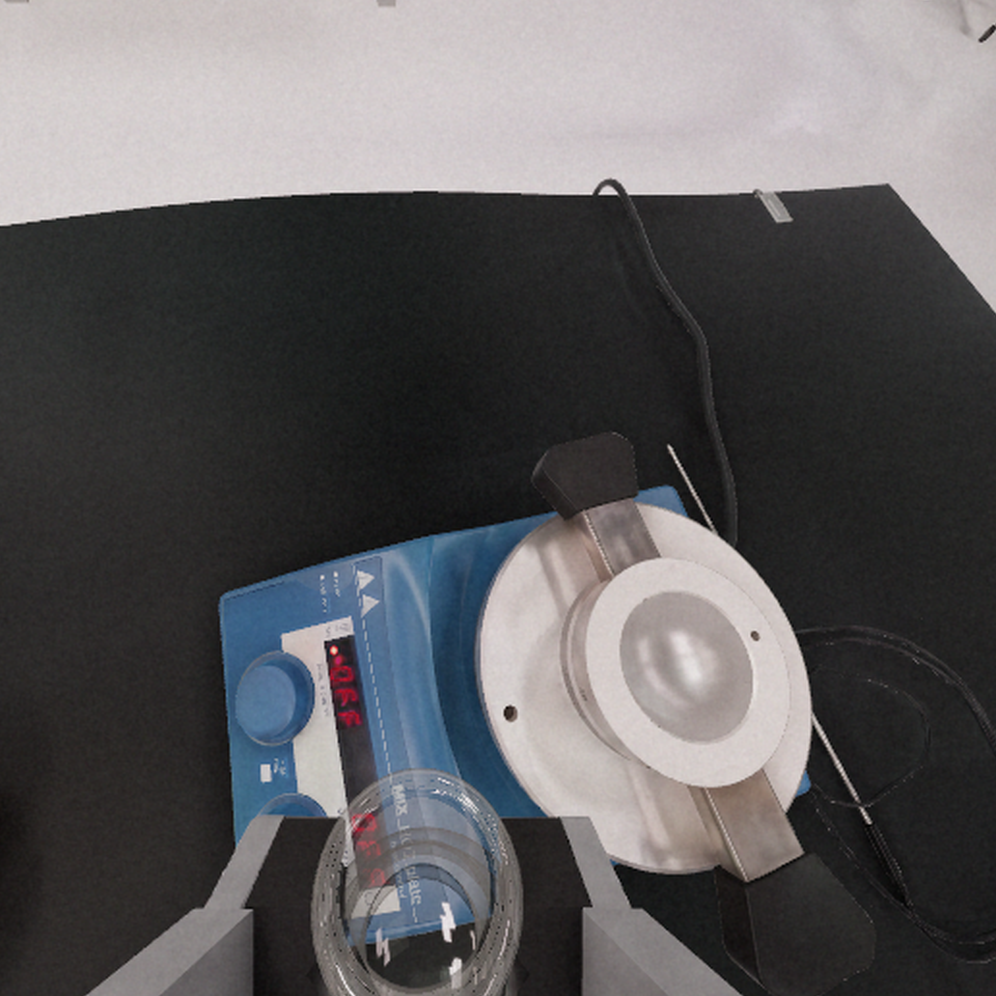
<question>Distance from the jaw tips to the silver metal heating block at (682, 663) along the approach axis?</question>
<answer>109 mm</answer>
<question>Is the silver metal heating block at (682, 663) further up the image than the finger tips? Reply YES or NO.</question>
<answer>YES</answer>
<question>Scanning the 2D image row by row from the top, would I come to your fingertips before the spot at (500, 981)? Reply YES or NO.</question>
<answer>YES</answer>
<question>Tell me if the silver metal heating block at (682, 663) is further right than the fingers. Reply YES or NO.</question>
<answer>YES</answer>
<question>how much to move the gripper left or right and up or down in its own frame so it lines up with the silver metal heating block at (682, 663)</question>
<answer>right 105 mm and down 16 mm</answer>
